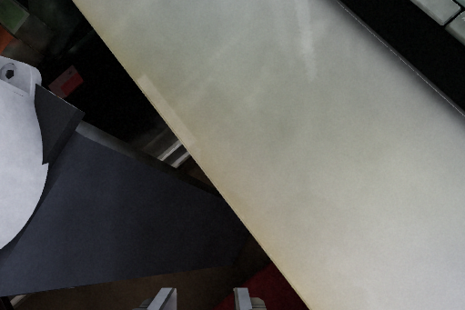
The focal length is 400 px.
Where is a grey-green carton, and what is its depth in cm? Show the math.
Position in the image: (9, 18)
Edge pixels: (7, 29), (25, 8)
Size in the image = √((25 - 7)² + (29 - 8)²) = 28 px
Physical size ≈ 4.4 cm
Distance = focal length × physical size / size in the image = 400 × 4.4 / 28 = 62.9 cm
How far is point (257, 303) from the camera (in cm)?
18.3
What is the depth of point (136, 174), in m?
0.39
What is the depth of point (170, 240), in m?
0.56
